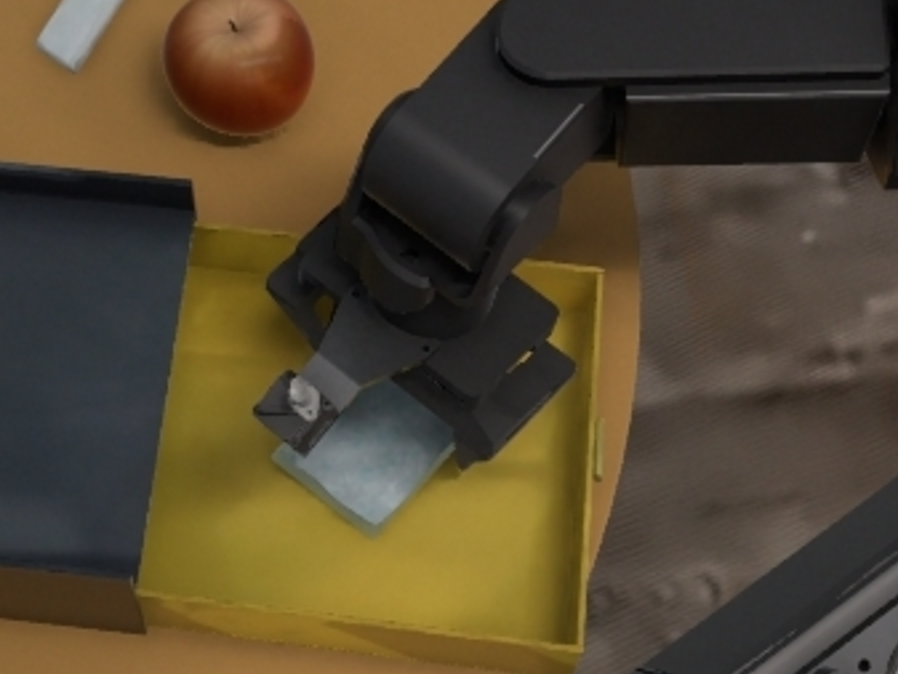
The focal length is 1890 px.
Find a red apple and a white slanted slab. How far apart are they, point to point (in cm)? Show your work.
Red apple: at (251, 75), depth ~ 95.4 cm
White slanted slab: at (67, 49), depth ~ 103.6 cm
Offset across the image ~ 10.5 cm
Depth offset = 103.6 - 95.4 = 8.2 cm
Straight-line distance = sqrt(offset across the image**2 + depth offset**2) = sqrt(10.5**2 + 8.2**2) = 13.3 cm
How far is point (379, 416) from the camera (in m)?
0.926
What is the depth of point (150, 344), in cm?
89.8
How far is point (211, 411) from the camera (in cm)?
93.9
